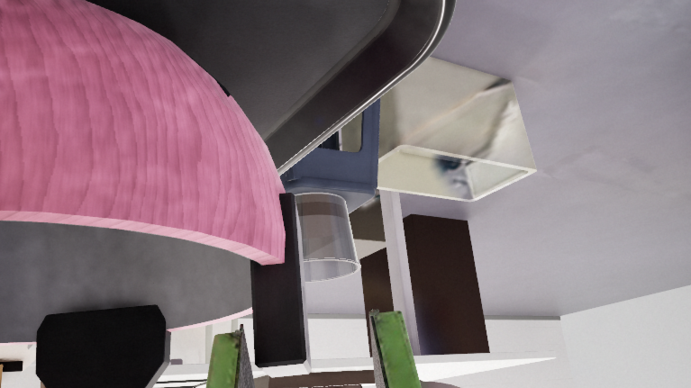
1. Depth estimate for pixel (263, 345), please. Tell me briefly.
I'd estimate 0.5 ft.
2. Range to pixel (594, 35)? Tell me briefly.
6.1 ft or so.
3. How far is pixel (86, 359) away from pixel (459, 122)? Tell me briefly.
That's roughly 5.5 ft.
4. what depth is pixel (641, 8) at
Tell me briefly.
Roughly 5.8 ft from the viewpoint.
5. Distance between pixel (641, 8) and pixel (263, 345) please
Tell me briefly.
I get 6.2 ft.
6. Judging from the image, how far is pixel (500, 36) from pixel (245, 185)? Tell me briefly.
My estimate is 5.9 ft.
